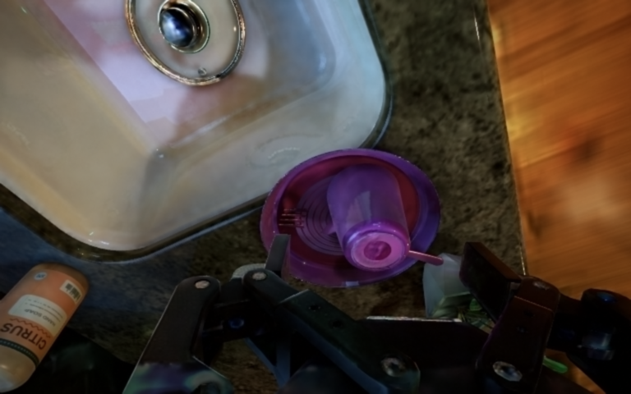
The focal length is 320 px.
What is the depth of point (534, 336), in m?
0.082
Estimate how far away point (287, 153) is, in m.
0.375
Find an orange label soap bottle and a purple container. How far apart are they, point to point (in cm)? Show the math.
Orange label soap bottle: at (43, 296), depth ≈ 34.4 cm
Purple container: at (370, 203), depth ≈ 26.8 cm
Difference across the image ≈ 35.3 cm
Depth difference = 34.4 - 26.8 = 7.6 cm
Total distance = sqrt(difference across the image^2 + depth difference^2) = sqrt(35.3^2 + 7.6^2) = 36.1 cm
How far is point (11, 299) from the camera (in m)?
0.332
